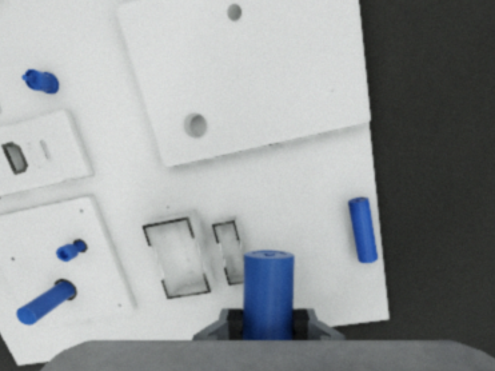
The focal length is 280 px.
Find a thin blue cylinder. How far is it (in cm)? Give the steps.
Pixel: (364, 239)
Endpoints: (358, 197), (368, 262)
Apparent size = sqrt((368 - 358)^2 + (262 - 197)^2) = 66 px
True size ≈ 5.1 cm
Depth = focal length * true size / apparent size = 280 * 5.1 / 66 = 21.6 cm
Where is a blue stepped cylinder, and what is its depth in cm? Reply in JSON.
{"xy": [52, 87], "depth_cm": 20.6}
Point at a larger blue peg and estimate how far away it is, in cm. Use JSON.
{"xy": [48, 299], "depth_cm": 22.8}
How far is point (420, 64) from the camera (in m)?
0.19
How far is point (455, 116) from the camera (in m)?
0.20
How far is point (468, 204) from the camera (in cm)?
21.6
